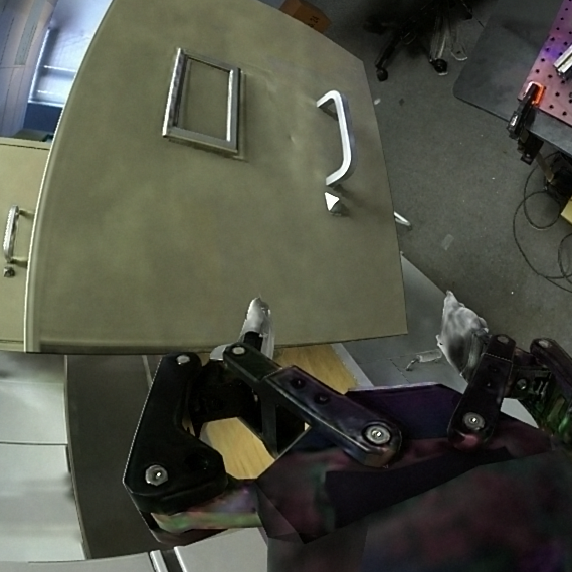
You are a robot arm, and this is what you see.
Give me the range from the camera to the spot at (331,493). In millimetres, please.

~61 millimeters.

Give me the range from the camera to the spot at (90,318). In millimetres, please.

~150 millimeters.

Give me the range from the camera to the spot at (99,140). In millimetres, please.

~162 millimeters.

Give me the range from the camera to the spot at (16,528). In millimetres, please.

~498 millimeters.

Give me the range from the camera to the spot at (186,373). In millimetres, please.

~99 millimeters.

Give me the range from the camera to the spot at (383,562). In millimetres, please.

~31 millimeters.

